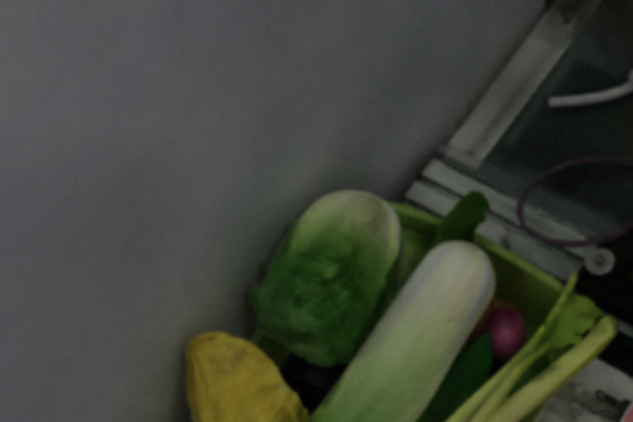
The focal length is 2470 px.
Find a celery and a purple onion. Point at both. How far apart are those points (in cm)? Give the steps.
Celery: pixel (491, 416), depth ≈ 219.4 cm
Purple onion: pixel (505, 332), depth ≈ 228.9 cm
Gap across the image ≈ 7.2 cm
Depth gap = 228.9 − 219.4 = 9.5 cm
Straight-line distance = √(gap across the image² + depth gap²) = √(7.2² + 9.5²) = 11.9 cm
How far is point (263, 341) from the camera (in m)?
2.309
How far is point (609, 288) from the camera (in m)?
2.355
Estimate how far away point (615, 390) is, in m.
2.316
